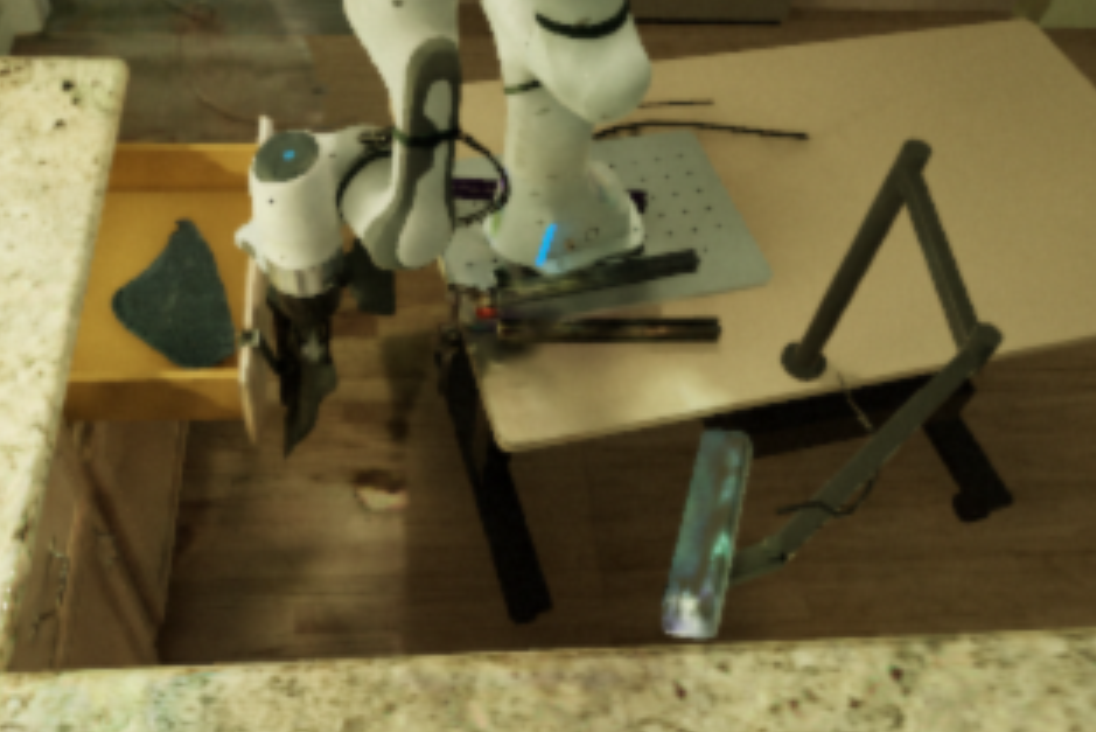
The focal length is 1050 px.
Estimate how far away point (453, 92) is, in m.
1.004
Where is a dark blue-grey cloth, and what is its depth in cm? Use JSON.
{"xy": [183, 288], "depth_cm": 146.3}
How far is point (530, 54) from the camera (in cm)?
120.2
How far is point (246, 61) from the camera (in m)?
2.935
